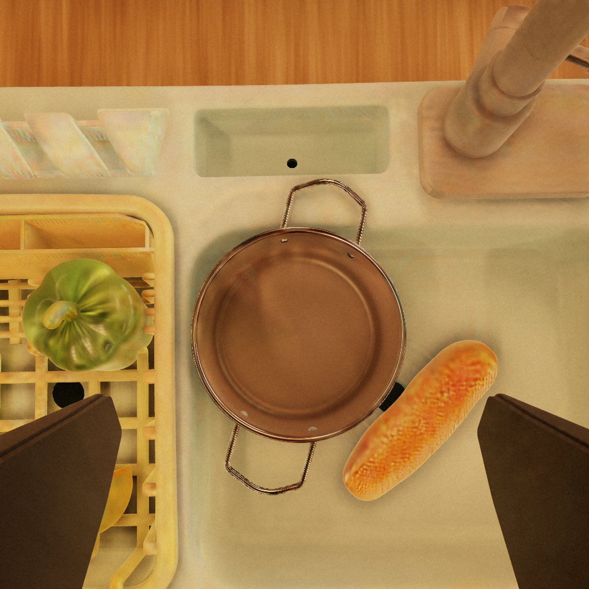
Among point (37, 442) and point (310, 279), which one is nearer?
point (37, 442)

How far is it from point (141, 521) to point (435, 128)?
243 mm

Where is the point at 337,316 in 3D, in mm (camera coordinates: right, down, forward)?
(23, 12, 359)

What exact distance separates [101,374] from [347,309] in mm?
135

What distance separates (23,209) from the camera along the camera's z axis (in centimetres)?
30.1

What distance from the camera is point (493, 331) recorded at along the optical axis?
362 millimetres

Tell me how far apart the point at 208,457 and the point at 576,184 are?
0.730 feet

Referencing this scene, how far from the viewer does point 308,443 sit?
35.6cm

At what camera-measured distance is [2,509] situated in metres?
0.076

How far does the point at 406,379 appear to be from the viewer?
363 mm

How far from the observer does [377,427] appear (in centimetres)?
33.6

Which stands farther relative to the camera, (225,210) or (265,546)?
(265,546)

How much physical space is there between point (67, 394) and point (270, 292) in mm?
133

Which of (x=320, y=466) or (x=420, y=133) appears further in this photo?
(x=320, y=466)

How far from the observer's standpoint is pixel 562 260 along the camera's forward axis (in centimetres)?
35.4

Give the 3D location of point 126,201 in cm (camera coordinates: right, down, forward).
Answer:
(-7.7, -4.3, 30.1)

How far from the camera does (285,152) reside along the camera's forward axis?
13.75 inches
